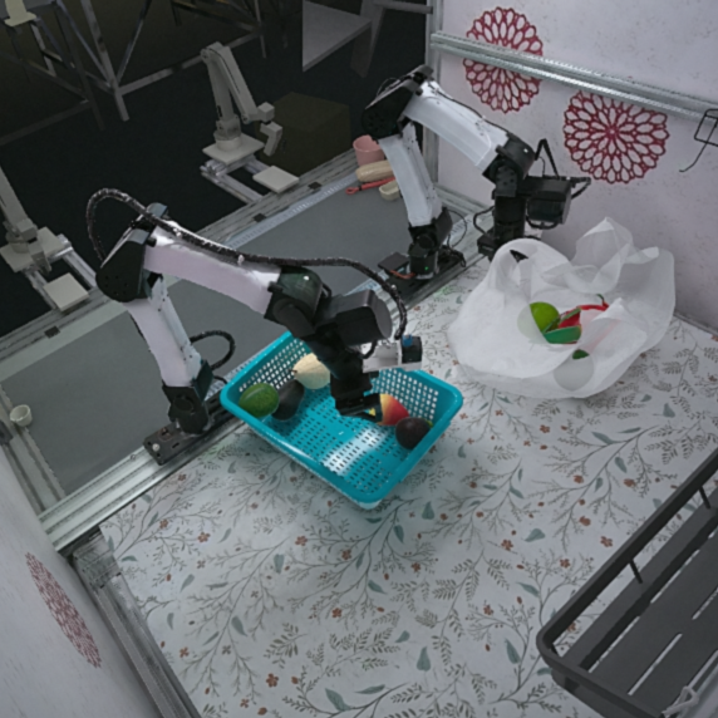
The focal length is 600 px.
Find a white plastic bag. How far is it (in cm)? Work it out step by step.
Pixel: (503, 350)
Edges: (517, 393), (622, 226)
Span in pixels = sqrt((622 - 517)^2 + (393 - 226)^2) = 197 px
Actual span: about 30.5 cm
Depth = focal length * actual span / span in pixels = 600 * 30.5 / 197 = 92.9 cm
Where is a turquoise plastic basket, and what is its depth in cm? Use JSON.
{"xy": [448, 399], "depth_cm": 100.6}
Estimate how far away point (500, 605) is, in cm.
85.8
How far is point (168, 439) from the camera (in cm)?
111.6
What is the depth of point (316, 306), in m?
0.864
